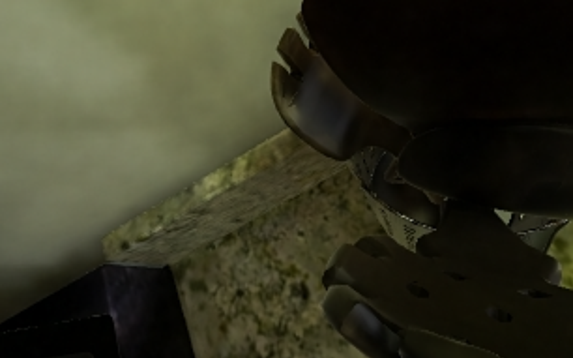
From the camera, how far is the spot at pixel 360,0, in mm?
Answer: 68 mm
The spot at pixel 249,62 vs the black utensil seen at 474,321: is the first one nearer the camera?
Answer: no
If I'm looking through this camera, how far away is the spot at pixel 186,355, in mm?
Answer: 358 mm
Report the depth value at the spot at pixel 107,94. [mm]
Answer: 183 mm
i need the depth for the spot at pixel 263,282
[mm]
Answer: 365 mm
